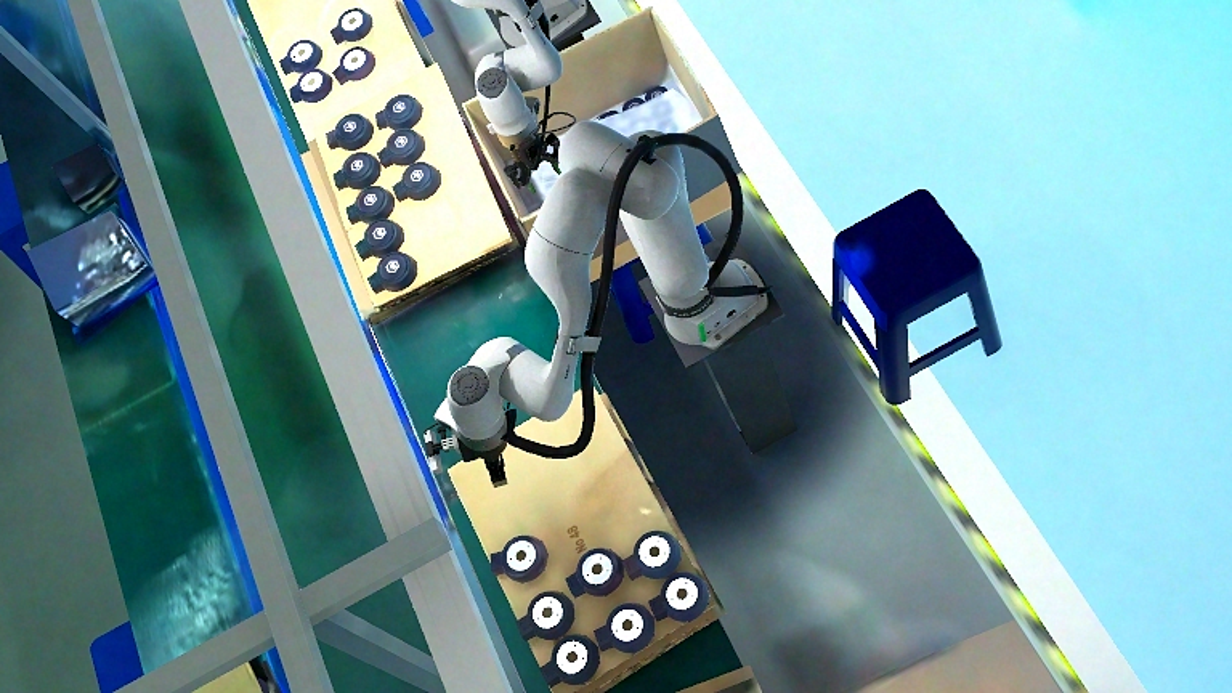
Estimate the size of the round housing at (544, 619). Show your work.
Real span ~ 11.7 cm
Edges: (524, 640), (567, 597)
Apparent span = sqrt((567 - 524)**2 + (640 - 597)**2) = 61 px
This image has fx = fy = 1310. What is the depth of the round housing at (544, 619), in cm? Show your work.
Depth = focal length * real span / apparent span = 1310 * 11.7 / 61 = 251.3 cm
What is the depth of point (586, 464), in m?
2.634
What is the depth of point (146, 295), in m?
3.222
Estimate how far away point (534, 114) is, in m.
2.846
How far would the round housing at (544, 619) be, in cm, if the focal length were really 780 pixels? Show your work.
Depth = focal length * real span / apparent span = 780 * 11.7 / 61 = 149.6 cm
